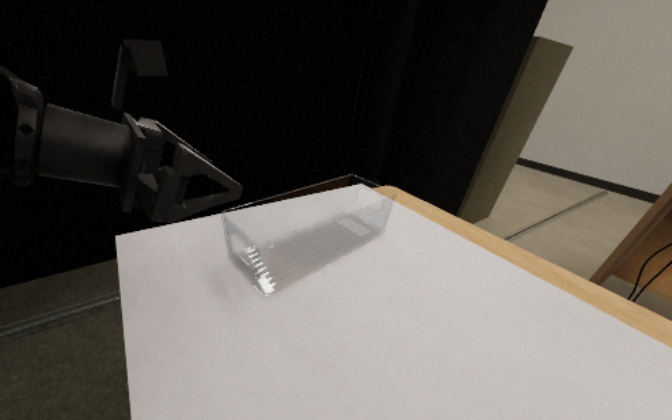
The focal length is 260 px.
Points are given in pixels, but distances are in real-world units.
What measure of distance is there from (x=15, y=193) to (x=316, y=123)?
1322 mm

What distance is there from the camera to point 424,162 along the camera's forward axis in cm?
160.5

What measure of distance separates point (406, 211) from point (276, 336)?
0.37 metres

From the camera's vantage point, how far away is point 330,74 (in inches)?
54.13

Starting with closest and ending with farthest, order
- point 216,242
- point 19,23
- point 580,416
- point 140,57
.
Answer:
point 140,57
point 580,416
point 216,242
point 19,23

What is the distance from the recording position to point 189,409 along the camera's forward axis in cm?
18.5

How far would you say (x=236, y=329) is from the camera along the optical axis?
253 mm

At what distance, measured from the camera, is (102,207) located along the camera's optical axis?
1.07 meters

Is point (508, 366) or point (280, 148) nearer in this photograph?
point (508, 366)

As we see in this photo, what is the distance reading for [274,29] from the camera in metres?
1.17

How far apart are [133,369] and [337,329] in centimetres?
19.1

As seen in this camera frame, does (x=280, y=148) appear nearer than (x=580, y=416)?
No

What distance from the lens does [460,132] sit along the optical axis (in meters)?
1.54

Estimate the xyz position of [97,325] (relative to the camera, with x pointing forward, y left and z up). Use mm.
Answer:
(873, 916, -443)

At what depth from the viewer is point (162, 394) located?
0.19 meters

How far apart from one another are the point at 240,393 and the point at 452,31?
1643 millimetres

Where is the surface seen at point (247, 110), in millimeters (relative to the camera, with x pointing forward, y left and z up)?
(1253, 439, 469)

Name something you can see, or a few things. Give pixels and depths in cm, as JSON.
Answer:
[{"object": "clear plastic bin", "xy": [295, 222], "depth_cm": 41.8}]
